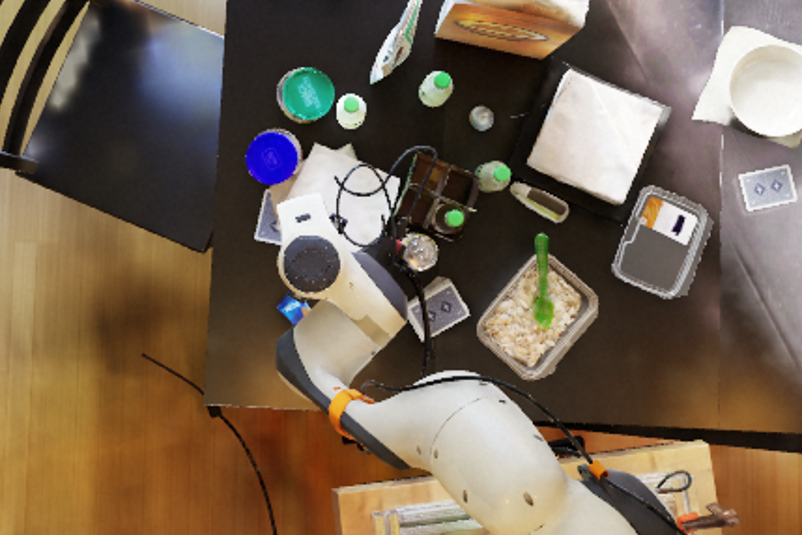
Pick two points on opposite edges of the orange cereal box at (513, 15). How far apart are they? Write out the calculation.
Actual span ~ 20.4 cm
Edges: (445, 1), (579, 30)
Apparent span = sqrt((579 - 445)**2 + (30 - 1)**2) = 137 px
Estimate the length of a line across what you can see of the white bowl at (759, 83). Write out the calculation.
Actual span ~ 15.8 cm
Edges: (772, 43), (772, 136)
Apparent span = 136 - 43 = 93 px
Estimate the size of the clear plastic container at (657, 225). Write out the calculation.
Actual span ~ 17.1 cm
Edges: (645, 289), (681, 196)
Apparent span = sqrt((681 - 645)**2 + (289 - 196)**2) = 100 px
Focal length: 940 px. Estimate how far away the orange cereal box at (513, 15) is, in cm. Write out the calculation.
Depth = focal length * actual span / apparent span = 940 * 20.4 / 137 = 140.0 cm
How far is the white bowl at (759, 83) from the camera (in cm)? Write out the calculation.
Depth = focal length * actual span / apparent span = 940 * 15.8 / 93 = 159.7 cm
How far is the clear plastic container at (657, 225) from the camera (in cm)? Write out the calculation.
Depth = focal length * actual span / apparent span = 940 * 17.1 / 100 = 160.7 cm
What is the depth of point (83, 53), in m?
1.909
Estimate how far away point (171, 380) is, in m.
2.317
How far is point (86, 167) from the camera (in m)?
1.892
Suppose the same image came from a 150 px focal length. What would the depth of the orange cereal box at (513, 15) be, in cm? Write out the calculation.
Depth = focal length * actual span / apparent span = 150 * 20.4 / 137 = 22.3 cm
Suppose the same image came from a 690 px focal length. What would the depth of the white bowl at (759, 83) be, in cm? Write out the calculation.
Depth = focal length * actual span / apparent span = 690 * 15.8 / 93 = 117.2 cm
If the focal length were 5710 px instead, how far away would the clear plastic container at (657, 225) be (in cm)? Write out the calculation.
Depth = focal length * actual span / apparent span = 5710 * 17.1 / 100 = 976.4 cm
